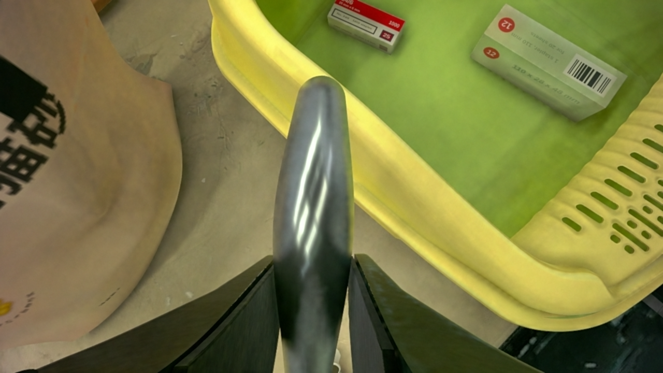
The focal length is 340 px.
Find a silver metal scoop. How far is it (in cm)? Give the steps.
Location: (327, 194)
Edge pixels: (273, 224), (354, 224)
Apparent size = 354 - 273 = 81 px
True size ~ 1.9 cm
Depth = focal length * true size / apparent size = 340 * 1.9 / 81 = 8.0 cm
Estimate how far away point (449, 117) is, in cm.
31.4
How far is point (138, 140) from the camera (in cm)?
23.8
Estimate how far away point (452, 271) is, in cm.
21.6
